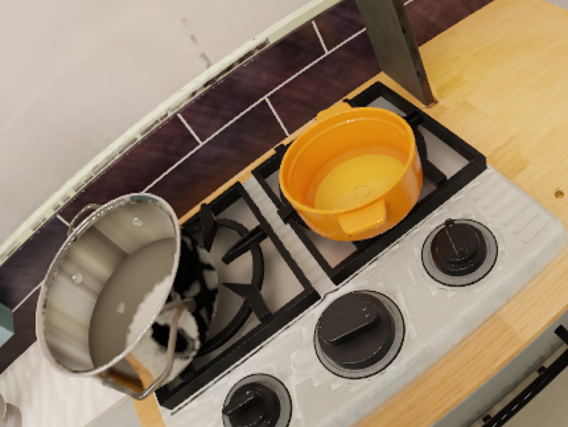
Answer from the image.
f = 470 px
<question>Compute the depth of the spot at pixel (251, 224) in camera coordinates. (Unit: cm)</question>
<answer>The spot at pixel (251, 224) is at a depth of 38.4 cm.</answer>
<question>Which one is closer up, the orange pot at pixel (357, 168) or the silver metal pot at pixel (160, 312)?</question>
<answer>In the depth comparison of the orange pot at pixel (357, 168) and the silver metal pot at pixel (160, 312), the closer one is the silver metal pot.</answer>
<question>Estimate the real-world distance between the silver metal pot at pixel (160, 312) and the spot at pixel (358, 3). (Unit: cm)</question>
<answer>Measured point to point, the silver metal pot at pixel (160, 312) and the spot at pixel (358, 3) are 30.5 cm apart.</answer>
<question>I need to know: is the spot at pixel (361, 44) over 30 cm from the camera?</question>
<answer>Yes.</answer>
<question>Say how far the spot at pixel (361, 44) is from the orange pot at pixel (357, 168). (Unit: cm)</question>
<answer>Straight-line distance, the spot at pixel (361, 44) to the orange pot at pixel (357, 168): 15.7 cm.</answer>
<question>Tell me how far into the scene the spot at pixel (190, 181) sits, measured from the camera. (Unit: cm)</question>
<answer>The depth of the spot at pixel (190, 181) is 43.8 cm.</answer>
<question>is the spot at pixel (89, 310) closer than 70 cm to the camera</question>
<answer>Yes.</answer>
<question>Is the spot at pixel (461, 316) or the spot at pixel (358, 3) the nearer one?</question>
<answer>Of the spot at pixel (461, 316) and the spot at pixel (358, 3), the lower depth value goes to the spot at pixel (461, 316).</answer>
